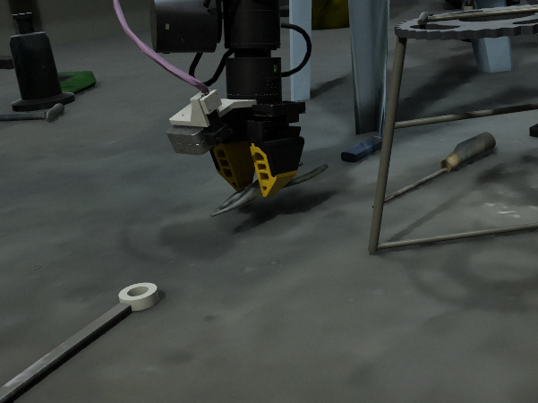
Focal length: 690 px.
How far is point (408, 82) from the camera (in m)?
1.40
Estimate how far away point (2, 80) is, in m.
2.21
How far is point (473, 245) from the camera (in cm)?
62.2
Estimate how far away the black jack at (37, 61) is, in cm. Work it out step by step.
Actual size ≈ 22.2 cm
Edges: (31, 12), (43, 109)
Size in pixels = √((43 - 31)² + (109 - 12)²) = 98 px
Depth = focal length × actual size / size in pixels = 690 × 22.2 / 98 = 156.3 cm
